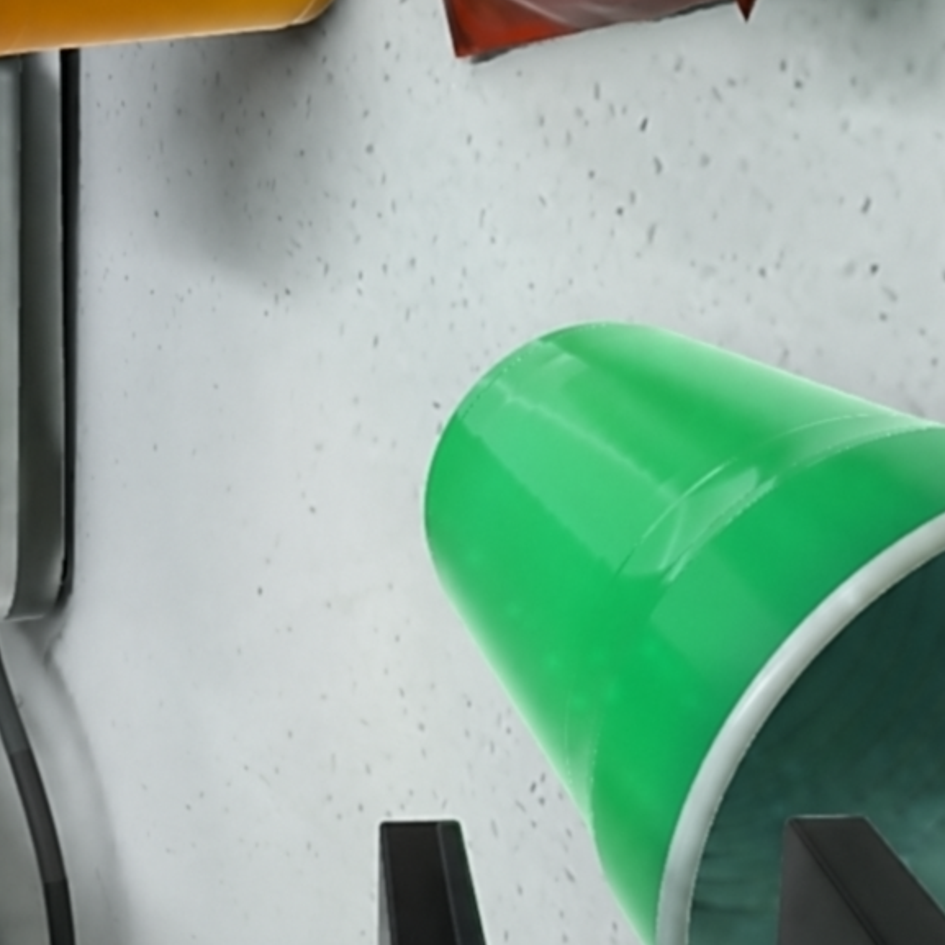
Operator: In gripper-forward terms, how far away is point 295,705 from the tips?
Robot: approx. 12 inches
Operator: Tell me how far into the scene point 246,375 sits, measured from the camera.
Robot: approx. 19 inches
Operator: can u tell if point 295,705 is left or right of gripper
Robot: left
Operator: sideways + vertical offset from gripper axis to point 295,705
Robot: 1 inch to the left, 3 inches down
